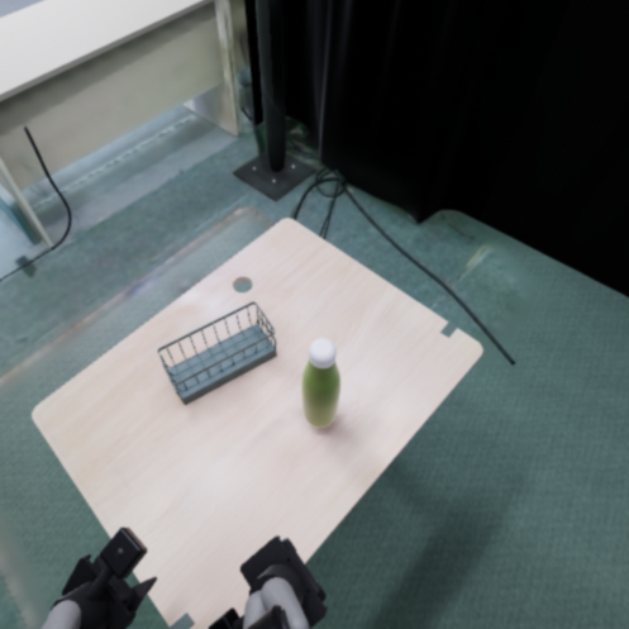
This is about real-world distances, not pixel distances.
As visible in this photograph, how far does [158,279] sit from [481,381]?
4.412 feet

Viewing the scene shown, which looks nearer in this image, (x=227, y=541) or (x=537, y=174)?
(x=227, y=541)

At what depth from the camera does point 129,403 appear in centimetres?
98.8

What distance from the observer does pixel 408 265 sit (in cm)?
209.5

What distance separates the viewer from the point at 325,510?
2.947ft

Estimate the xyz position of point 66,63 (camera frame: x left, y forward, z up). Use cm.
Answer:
(94.6, 162.4, 95.8)

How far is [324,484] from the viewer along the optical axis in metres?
0.923

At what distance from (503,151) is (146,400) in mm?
1668

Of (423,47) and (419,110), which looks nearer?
(423,47)

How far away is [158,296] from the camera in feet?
6.447

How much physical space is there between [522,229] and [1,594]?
2290mm

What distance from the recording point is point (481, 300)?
200.4cm

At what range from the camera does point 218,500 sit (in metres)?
0.896

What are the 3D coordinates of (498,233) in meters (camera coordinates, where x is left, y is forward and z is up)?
(-0.797, 2.207, 0.371)

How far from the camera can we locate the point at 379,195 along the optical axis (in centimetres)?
230.0

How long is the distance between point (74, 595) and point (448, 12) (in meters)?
1.821

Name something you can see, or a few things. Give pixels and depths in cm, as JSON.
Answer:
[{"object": "green bottle", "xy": [314, 395], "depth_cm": 84.3}, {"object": "dark gray wire basket", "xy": [247, 357], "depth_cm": 102.0}]

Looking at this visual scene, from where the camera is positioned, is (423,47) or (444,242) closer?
(423,47)
